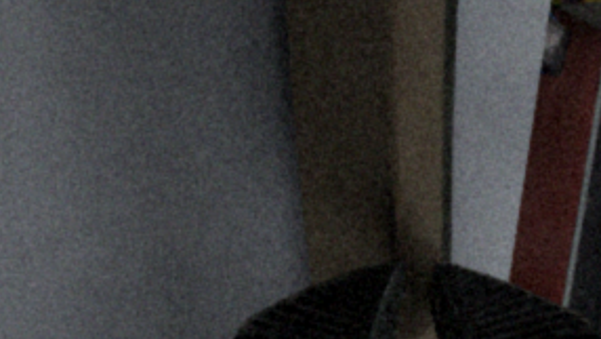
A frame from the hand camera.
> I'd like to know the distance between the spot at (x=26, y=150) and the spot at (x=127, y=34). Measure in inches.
1.6 in or so.
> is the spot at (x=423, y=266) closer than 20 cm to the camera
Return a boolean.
True
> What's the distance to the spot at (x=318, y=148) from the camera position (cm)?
Its depth is about 14.9 cm.
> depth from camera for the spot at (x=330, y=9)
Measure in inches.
Roughly 5.1 in from the viewpoint.
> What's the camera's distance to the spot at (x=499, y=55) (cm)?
The spot at (x=499, y=55) sits about 25.9 cm away.
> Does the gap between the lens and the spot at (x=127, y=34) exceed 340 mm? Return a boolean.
False
